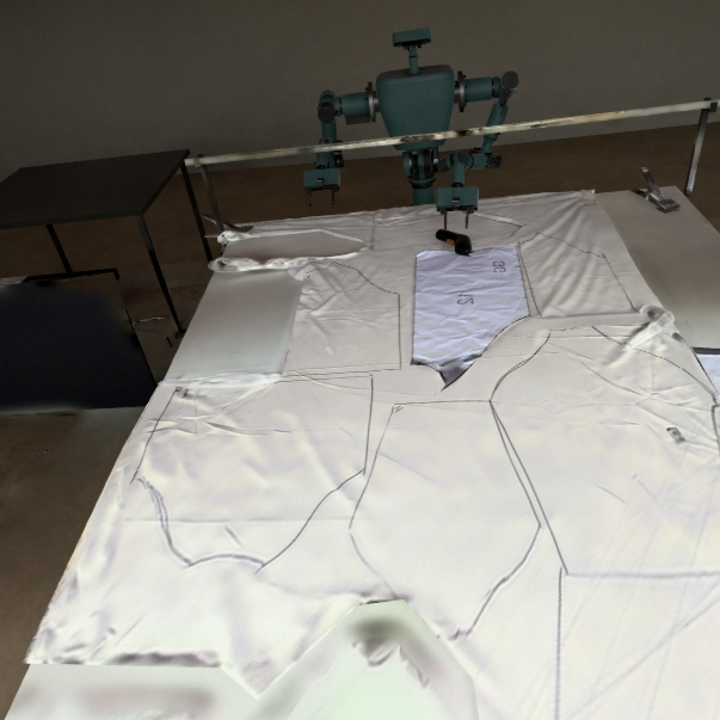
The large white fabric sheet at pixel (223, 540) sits 4.8 feet from the camera.
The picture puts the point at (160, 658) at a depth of 4.1 feet.
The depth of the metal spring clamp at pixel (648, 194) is 8.4 feet.
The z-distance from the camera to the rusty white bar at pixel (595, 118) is 7.9 feet.
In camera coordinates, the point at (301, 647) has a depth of 4.0 feet.
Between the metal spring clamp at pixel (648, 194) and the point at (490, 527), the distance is 5.8 feet.
